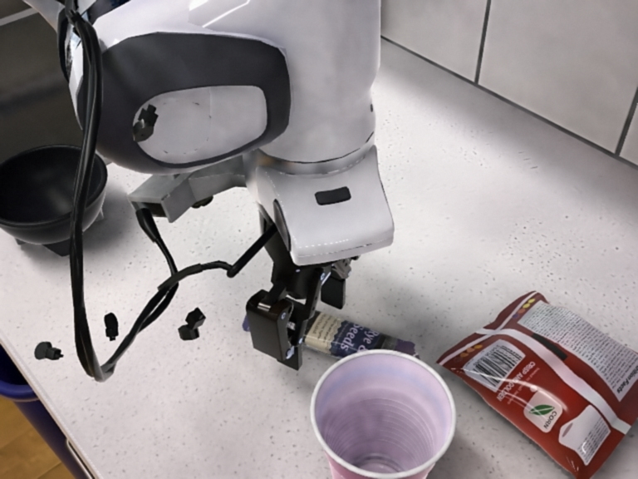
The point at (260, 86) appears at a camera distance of 36.2 cm.
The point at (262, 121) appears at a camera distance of 37.8 cm.
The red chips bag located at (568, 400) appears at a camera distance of 52.9 cm.
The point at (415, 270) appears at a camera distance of 69.0 cm.
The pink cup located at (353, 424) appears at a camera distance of 51.8 cm.
